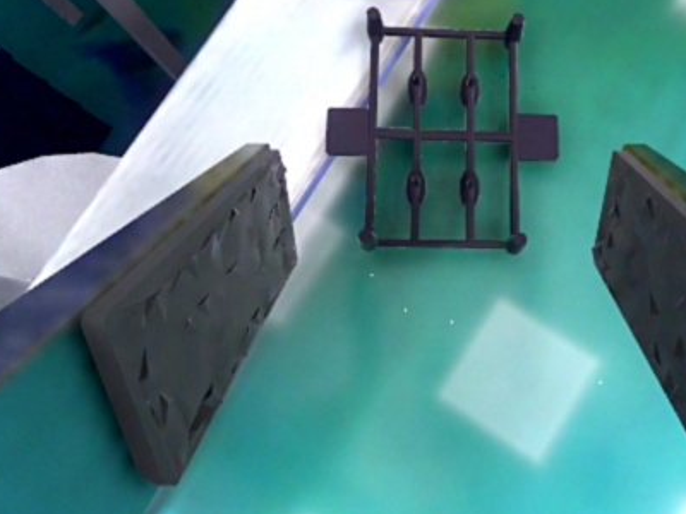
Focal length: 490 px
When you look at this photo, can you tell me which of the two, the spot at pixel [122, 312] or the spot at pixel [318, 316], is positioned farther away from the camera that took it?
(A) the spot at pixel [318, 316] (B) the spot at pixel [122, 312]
A
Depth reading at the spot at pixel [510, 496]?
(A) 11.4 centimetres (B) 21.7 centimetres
A
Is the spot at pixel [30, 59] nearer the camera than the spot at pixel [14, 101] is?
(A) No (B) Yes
A
